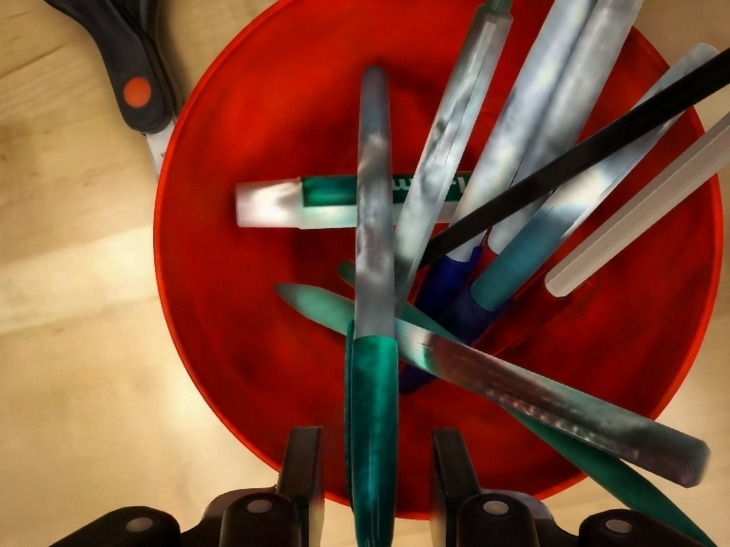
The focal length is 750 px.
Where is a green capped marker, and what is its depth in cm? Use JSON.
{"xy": [373, 116], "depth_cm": 22.1}
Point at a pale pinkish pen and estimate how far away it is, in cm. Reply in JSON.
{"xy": [609, 236], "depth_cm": 18.8}
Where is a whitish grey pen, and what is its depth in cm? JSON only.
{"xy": [429, 171], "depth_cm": 19.5}
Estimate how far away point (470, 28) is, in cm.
17.8
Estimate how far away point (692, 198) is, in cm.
17.9
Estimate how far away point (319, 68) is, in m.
0.224
